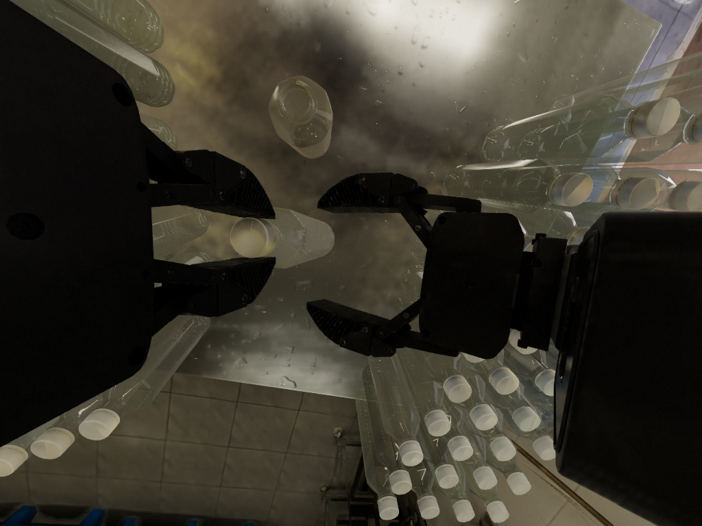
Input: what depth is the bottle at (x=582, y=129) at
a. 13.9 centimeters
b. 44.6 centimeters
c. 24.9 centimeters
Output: c
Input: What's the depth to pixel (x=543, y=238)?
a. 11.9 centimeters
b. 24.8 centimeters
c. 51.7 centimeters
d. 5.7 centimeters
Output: a
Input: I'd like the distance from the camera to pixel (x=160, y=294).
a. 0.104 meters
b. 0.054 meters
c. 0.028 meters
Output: a
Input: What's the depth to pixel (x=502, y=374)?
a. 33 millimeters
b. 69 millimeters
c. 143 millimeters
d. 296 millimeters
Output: d
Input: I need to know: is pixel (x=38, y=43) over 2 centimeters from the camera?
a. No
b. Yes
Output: b
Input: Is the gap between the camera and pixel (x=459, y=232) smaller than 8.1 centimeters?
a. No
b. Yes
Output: a
